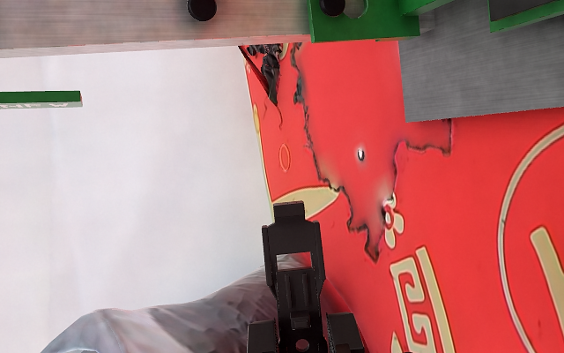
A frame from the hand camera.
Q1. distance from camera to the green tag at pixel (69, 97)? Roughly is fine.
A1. 24 cm

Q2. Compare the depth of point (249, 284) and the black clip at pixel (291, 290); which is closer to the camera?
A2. The black clip at pixel (291, 290)

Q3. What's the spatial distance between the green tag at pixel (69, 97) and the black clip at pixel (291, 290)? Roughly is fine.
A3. 14 cm

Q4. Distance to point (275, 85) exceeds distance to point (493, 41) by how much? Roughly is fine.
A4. 33 cm

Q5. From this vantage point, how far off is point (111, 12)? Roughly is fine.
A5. 25 cm

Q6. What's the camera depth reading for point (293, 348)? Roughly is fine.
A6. 17 cm

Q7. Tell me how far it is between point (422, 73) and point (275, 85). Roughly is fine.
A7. 29 cm

